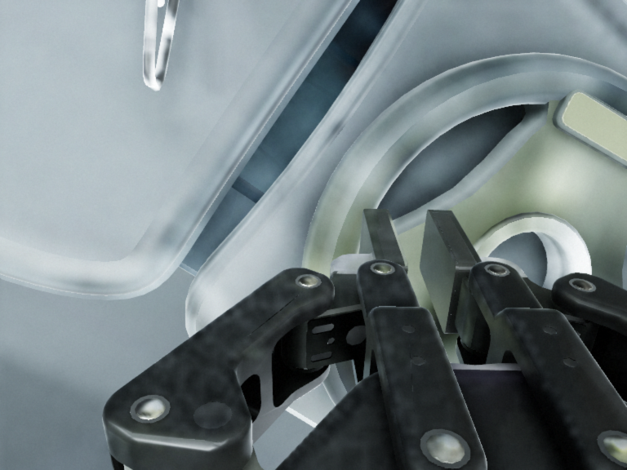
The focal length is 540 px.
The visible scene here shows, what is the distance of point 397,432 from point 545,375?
0.029 m

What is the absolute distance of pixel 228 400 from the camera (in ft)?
0.294

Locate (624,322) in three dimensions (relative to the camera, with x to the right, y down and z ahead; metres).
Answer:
(0.067, 0.019, 0.115)

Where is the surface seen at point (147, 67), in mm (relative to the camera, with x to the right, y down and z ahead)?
(-52, -53, 170)

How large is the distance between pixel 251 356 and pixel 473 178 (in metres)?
0.170

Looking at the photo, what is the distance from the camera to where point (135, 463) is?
85mm

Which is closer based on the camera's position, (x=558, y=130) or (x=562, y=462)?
(x=562, y=462)

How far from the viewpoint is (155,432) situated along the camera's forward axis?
0.083 m

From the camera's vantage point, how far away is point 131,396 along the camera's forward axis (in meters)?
0.089

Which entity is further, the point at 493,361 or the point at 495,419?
the point at 493,361

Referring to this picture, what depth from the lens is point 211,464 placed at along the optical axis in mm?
83

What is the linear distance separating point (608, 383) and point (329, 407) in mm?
194

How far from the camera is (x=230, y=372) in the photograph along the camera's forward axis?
0.096 meters

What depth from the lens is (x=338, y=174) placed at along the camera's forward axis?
227 mm

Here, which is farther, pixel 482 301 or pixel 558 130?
pixel 558 130

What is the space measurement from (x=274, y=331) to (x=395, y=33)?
174mm

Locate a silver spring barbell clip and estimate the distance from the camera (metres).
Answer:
(170, 19), 0.184 metres

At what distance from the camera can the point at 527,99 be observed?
0.231m
